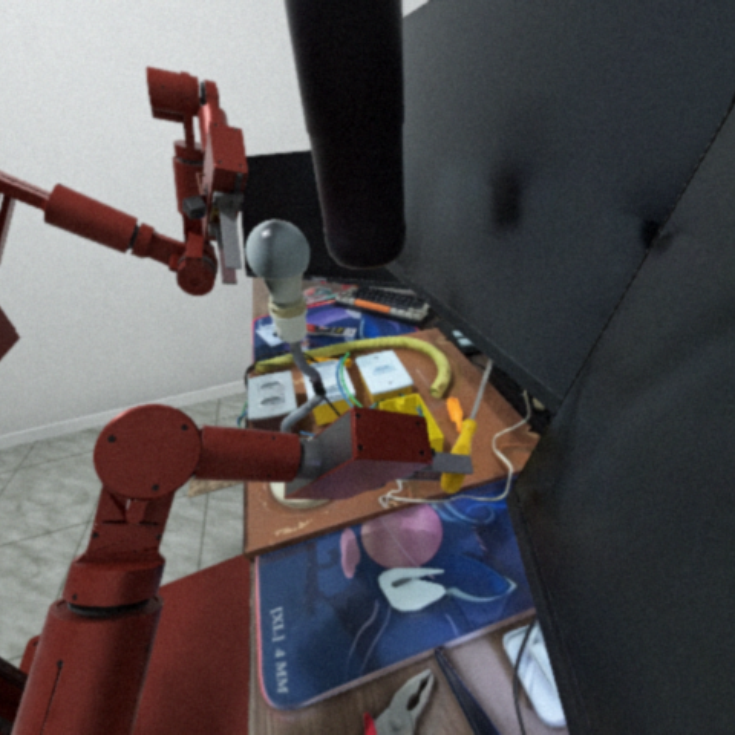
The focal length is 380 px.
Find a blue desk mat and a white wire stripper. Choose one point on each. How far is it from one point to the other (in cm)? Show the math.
Blue desk mat: at (352, 623), depth ≈ 40.5 cm
White wire stripper: at (403, 585), depth ≈ 42.8 cm
Difference in the image plane ≈ 6.2 cm
Depth difference = 42.8 − 40.5 = 2.3 cm
Total distance = √(difference in the image plane² + depth difference²) = √(6.2² + 2.3²) = 6.6 cm
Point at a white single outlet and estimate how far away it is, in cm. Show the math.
Position in the image: (375, 375)
Edge pixels: (361, 381), (406, 370)
Size in the image = √((406 − 361)² + (381 − 370)²) = 46 px
True size ≈ 8.1 cm
Distance = focal length × true size / size in the image = 380 × 8.1 / 46 = 66.9 cm
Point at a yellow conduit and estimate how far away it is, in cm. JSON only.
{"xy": [383, 343], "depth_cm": 83.7}
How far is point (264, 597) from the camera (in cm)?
43.7
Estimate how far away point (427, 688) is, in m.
0.349
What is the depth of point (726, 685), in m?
0.161
